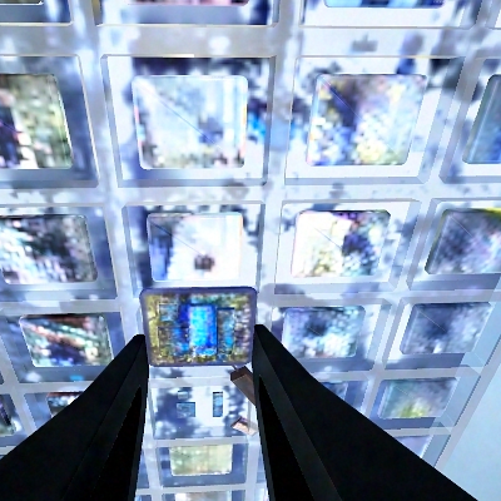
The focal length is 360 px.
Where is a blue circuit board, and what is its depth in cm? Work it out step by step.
Position in the image: (221, 313)
Endpoints: (146, 343), (252, 345)
Size in the image = √((252 - 146)² + (345 - 343)²) = 106 px
True size ≈ 3.2 cm
Depth = focal length · true size / size in the image = 360 · 3.2 / 106 = 10.9 cm
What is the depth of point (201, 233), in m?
0.124
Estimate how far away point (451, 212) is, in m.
0.126
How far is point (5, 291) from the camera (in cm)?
13.6
